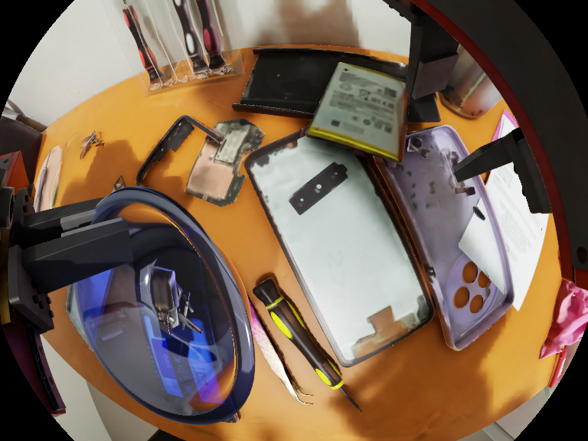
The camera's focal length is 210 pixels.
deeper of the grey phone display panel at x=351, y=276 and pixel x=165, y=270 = the grey phone display panel at x=351, y=276
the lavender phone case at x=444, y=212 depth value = 13.9 centimeters
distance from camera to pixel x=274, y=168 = 14.7 centimeters
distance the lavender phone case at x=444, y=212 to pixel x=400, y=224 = 4.4 centimeters
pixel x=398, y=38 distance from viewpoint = 14.8 centimeters
